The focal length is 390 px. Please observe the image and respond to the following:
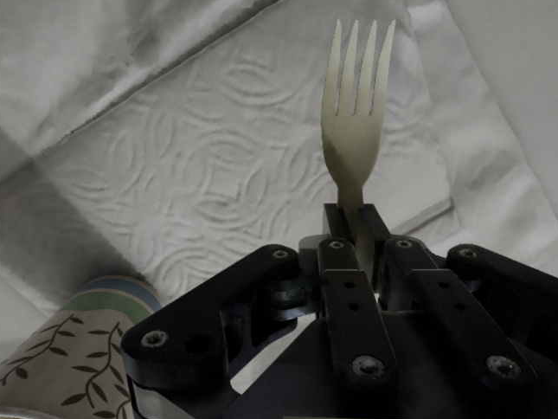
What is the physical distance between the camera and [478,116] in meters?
0.213

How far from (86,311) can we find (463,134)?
0.731 feet

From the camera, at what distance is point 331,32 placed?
19.6cm

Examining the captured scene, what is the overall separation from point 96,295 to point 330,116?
0.163m

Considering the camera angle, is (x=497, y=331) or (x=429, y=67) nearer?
(x=497, y=331)

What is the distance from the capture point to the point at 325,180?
22.5cm

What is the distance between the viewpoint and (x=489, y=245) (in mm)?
244

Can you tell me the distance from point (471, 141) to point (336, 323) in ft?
0.576

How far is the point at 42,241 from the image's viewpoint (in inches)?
9.43

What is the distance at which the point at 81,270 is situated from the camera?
0.812 ft

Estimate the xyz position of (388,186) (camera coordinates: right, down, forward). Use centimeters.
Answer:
(6.3, -1.3, 22.7)

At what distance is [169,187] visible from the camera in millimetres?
226

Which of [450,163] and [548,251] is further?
[548,251]

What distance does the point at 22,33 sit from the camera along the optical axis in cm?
19.7

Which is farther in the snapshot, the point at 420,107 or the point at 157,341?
the point at 420,107

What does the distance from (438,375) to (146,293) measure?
0.658 feet

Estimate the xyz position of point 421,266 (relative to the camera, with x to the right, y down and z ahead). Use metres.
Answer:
(0.041, 0.017, 0.114)
